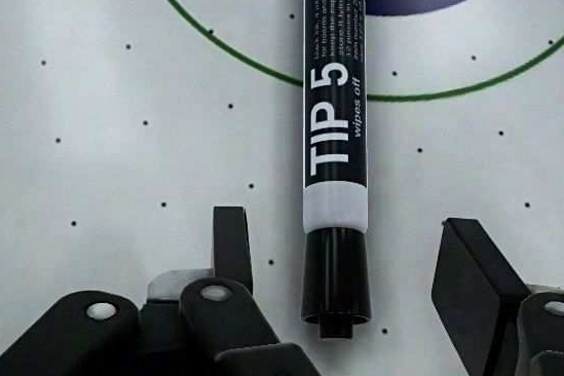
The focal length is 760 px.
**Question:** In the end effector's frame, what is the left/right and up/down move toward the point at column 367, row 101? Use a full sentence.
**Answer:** Getting the TCP in line with the point at column 367, row 101 takes 17 mm to the right and 17 mm up.

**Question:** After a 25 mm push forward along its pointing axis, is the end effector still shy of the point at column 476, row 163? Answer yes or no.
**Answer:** Yes

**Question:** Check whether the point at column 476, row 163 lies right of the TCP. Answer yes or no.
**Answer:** Yes

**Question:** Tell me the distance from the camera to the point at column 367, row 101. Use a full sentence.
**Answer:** The depth at the point at column 367, row 101 is 227 mm.

